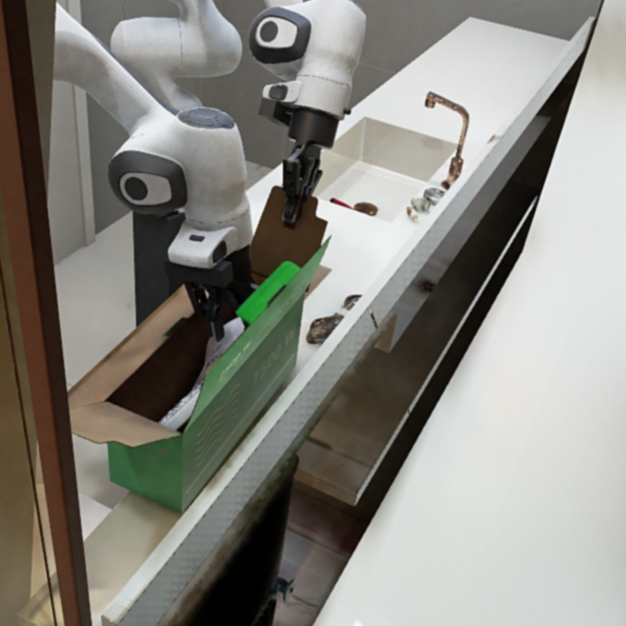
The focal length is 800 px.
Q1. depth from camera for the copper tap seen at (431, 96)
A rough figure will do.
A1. Estimated at 6 feet.

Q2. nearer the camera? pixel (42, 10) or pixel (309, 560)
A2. Pixel (42, 10) is nearer.

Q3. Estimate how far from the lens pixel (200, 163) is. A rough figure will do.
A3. Roughly 3 feet from the viewpoint.

